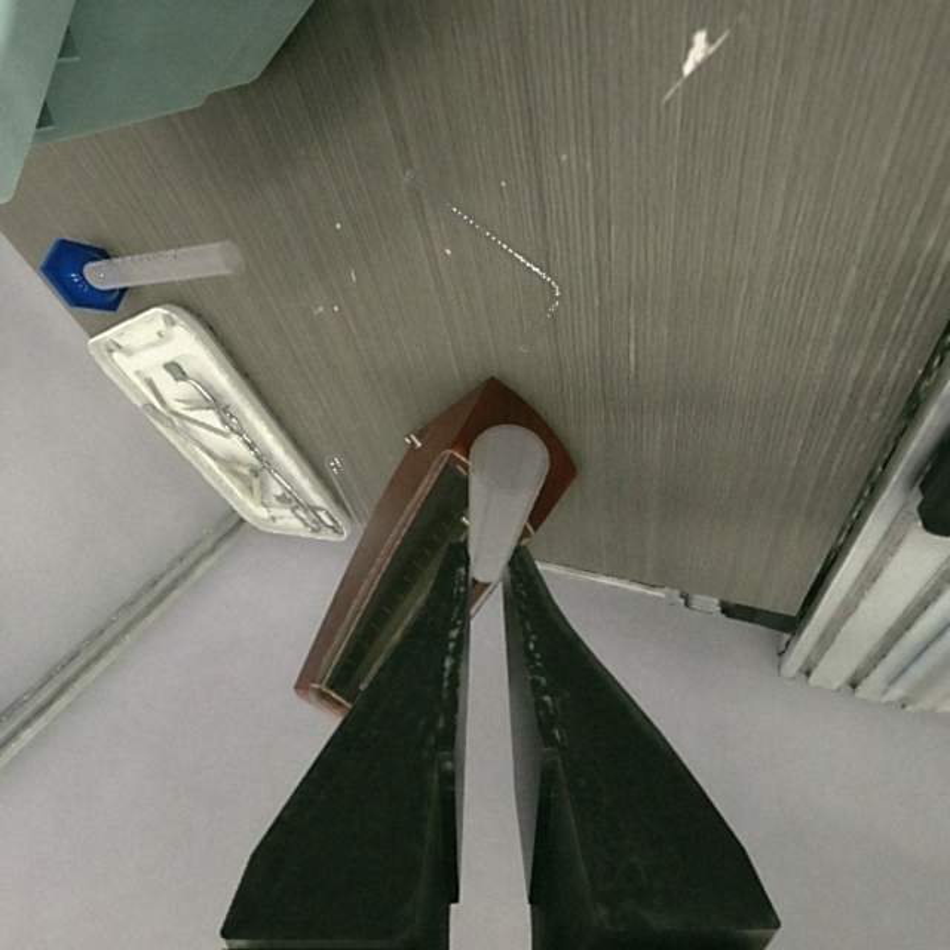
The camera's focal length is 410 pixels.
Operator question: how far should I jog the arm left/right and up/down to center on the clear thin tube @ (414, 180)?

Jog 0.034 m to the left and 0.127 m up.

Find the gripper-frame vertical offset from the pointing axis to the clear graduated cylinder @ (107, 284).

Jog 0.080 m up.

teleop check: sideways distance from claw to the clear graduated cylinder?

0.296 m to the left.

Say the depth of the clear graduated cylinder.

Looks like 0.328 m.

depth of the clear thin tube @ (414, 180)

The camera is 0.205 m from the clear thin tube @ (414, 180).

